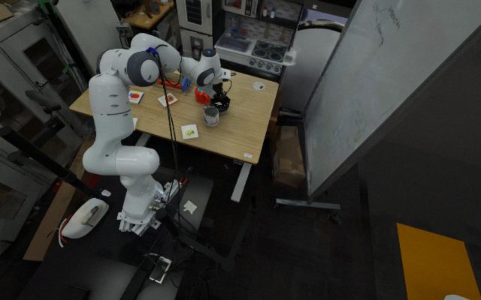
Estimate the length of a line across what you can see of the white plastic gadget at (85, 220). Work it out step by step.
Physical span: about 10.5 cm
Edge pixels: (76, 211), (93, 227)
Span in pixels = sqrt((93 - 76)^2 + (227 - 211)^2) = 23 px
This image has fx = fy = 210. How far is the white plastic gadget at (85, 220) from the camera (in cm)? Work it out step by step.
Depth = focal length * physical span / span in pixels = 210 * 10.5 / 23 = 95.9 cm
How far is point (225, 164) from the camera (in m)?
2.080
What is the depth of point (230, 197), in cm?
190.0
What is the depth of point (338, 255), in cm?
172.9
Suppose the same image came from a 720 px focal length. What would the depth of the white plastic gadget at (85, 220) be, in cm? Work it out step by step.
Depth = focal length * physical span / span in pixels = 720 * 10.5 / 23 = 328.7 cm
